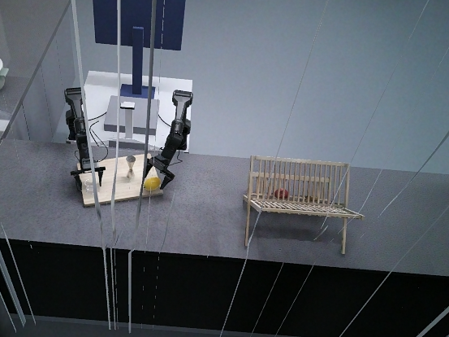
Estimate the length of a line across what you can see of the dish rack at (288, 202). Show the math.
Physical size ≈ 45.5 cm
Edges: (244, 200), (347, 208)
Size in the image = √((347 − 244)² + (208 − 200)²) = 103 px
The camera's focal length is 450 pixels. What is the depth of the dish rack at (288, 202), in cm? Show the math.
Depth = focal length × physical size ÷ size in the image = 450 × 45.5 ÷ 103 = 198.8 cm
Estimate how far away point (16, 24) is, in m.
3.174
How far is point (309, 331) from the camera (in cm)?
242.4
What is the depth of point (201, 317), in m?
2.372
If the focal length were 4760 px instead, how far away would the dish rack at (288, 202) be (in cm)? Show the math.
Depth = focal length × physical size ÷ size in the image = 4760 × 45.5 ÷ 103 = 2102.7 cm
